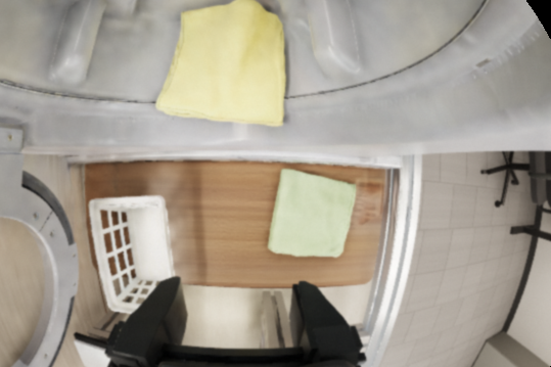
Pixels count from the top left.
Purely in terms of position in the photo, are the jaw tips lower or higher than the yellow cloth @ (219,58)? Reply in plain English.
The jaw tips are lower in the photo.
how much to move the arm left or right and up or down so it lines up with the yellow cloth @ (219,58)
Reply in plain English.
It needs 2cm left and 12cm up.
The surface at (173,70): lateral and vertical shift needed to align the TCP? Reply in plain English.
That's 6cm left and 12cm up.
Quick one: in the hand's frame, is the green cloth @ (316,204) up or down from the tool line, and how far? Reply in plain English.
It's 4cm down.
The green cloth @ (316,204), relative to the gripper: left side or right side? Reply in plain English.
Easy: right.
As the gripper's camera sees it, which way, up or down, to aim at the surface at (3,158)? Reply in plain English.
It's up.
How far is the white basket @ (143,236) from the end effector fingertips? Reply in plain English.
Looks like 24cm.
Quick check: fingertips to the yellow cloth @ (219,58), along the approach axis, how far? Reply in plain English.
10cm.
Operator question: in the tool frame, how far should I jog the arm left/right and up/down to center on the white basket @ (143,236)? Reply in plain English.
You'd move 14cm left and 8cm down.
